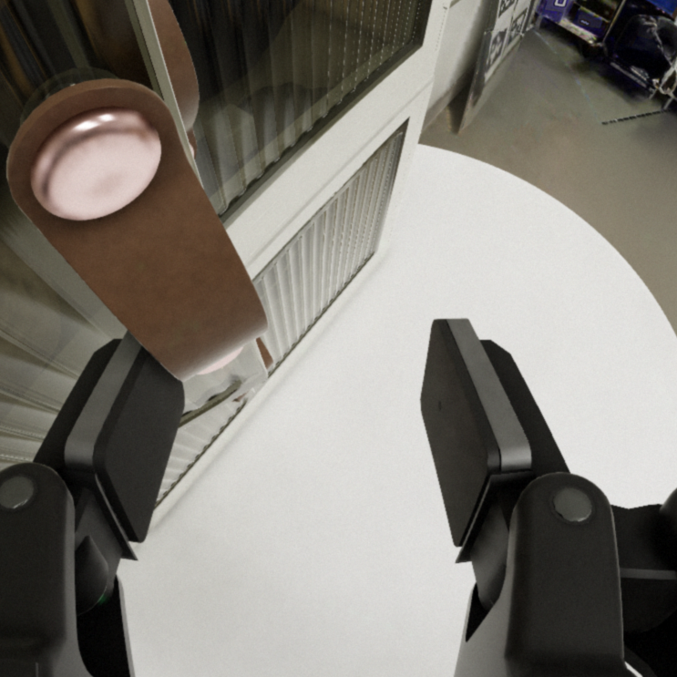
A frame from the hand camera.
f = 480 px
Camera distance of the spot at pixel (350, 117) in cm? Digits only. Answer: 23.4
distance from the spot at pixel (532, 626) to the spot at pixel (41, 545) in cm? Digits only. Answer: 4.8
checking depth order, the spot at pixel (41, 545) or the spot at pixel (220, 248) nearer the camera? Answer: spot at pixel (41, 545)
Along the viewing direction, how far away is the spot at pixel (166, 259) in cm? Digits only. Answer: 6.1
